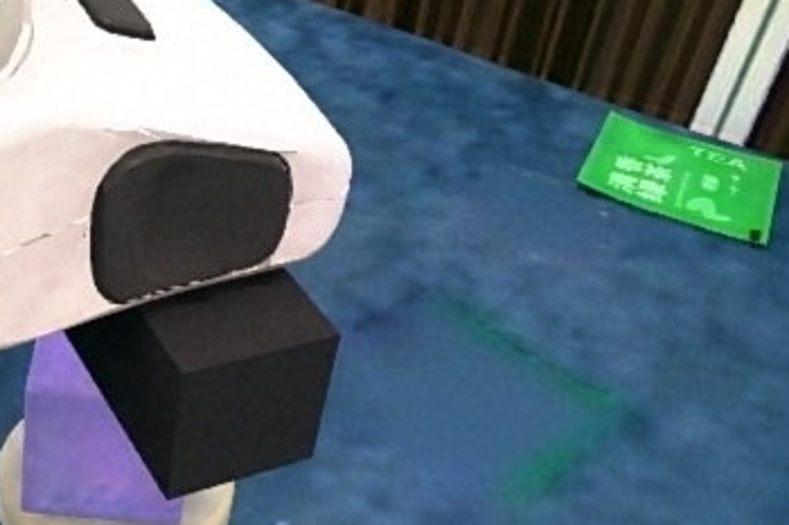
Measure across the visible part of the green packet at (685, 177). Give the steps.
Actual size: about 9.9 cm
Opposite edges: (590, 149), (772, 204)
Size in pixels = sqrt((772 - 590)^2 + (204 - 149)^2) = 190 px
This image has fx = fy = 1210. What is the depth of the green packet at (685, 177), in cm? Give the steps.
Distance = focal length * actual size / size in pixels = 1210 * 9.9 / 190 = 63.0 cm
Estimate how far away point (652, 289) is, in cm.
57.4
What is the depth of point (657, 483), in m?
0.474
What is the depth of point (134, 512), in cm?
26.2
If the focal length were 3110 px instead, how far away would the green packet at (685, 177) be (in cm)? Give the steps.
Distance = focal length * actual size / size in pixels = 3110 * 9.9 / 190 = 162.0 cm
